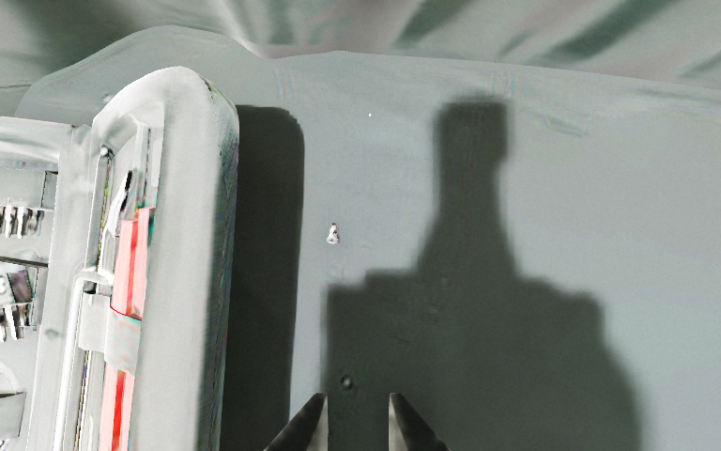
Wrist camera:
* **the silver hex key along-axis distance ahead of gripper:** 0.061 metres
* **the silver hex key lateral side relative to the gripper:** Left
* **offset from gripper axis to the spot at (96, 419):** 0.097 metres left, 0.034 metres down
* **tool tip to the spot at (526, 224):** 0.100 metres
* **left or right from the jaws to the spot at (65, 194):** Left
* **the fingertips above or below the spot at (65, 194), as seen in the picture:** Below
